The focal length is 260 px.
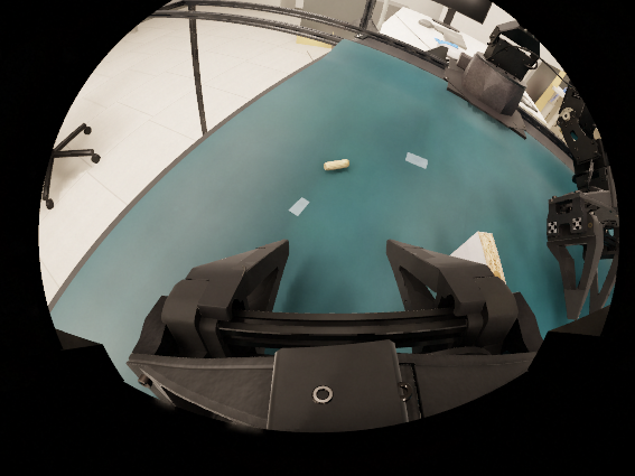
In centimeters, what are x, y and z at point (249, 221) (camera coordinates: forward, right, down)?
(20.4, -5.4, -1.3)

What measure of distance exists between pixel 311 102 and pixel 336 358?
32.0cm

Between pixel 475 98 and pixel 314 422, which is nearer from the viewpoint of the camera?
pixel 314 422

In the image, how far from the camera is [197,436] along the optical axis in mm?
17

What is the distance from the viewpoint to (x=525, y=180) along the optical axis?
0.323 m

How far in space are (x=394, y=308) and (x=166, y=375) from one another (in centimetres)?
16.3

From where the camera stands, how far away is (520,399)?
0.014 m

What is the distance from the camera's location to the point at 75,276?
0.149 m

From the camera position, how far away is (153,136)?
1.210m

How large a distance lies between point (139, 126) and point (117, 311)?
1.602 m

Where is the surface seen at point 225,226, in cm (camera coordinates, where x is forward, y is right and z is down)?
(19.8, -7.2, -0.8)

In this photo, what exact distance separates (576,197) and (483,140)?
235mm

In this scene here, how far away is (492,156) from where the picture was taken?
1.087 feet

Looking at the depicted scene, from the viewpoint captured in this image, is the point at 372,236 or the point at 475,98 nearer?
the point at 372,236

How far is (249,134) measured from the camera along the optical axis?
255mm

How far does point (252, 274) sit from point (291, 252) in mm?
91

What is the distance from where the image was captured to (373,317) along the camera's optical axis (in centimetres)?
8.9

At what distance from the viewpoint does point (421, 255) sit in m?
0.120

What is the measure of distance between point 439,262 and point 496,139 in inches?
15.95

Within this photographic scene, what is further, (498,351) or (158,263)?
(158,263)

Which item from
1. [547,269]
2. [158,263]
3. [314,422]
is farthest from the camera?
[547,269]

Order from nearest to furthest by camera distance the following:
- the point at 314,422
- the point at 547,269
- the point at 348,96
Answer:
the point at 314,422
the point at 547,269
the point at 348,96

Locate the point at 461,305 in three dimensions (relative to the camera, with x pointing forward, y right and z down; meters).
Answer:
(0.080, 0.050, 0.023)
